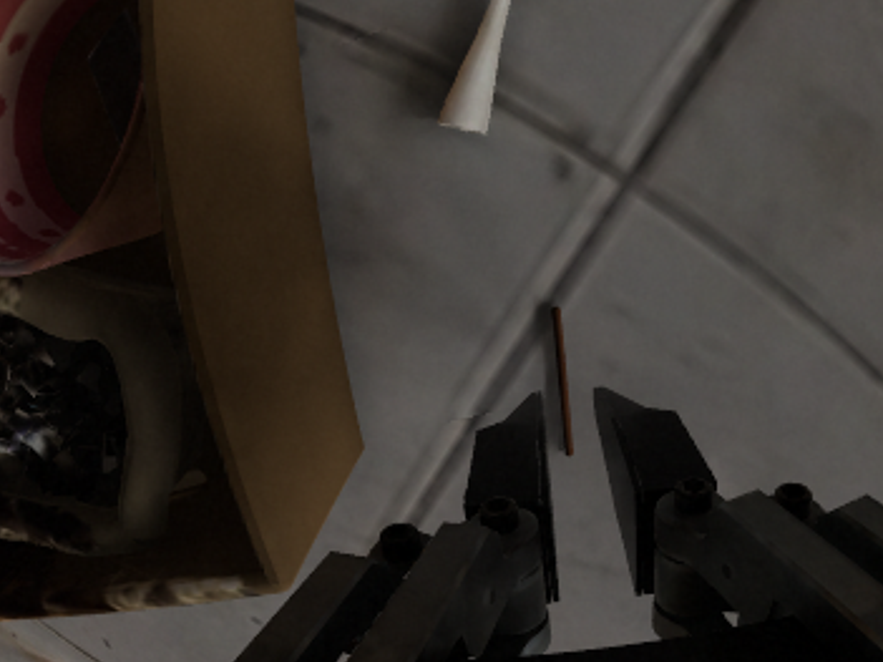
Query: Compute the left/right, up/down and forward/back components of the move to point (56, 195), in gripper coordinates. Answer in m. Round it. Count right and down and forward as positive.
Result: -0.15, -0.06, 0.01
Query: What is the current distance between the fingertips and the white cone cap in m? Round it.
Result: 0.08
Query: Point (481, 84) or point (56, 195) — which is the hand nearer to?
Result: point (481, 84)
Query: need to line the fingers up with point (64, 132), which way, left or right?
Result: left
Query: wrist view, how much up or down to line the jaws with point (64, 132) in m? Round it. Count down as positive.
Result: -0.08
